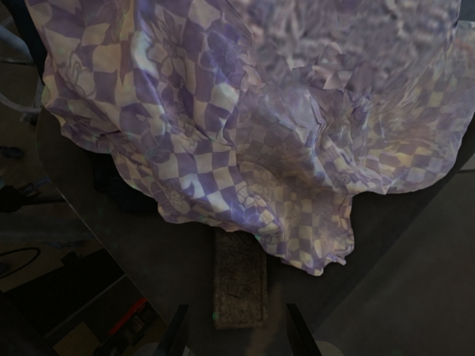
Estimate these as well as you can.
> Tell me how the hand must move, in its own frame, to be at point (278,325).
To get to point (278,325): 4.5 centimetres to the right, 5.8 centimetres down and 5.9 centimetres forward.
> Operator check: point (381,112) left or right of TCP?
Confirmed: right.
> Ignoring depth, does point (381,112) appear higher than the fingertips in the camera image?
Yes.
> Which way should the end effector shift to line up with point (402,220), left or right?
Easy: right.
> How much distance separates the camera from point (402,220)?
19.6 centimetres or so.
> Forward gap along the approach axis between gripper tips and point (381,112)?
2.9 centimetres from the fingertips.
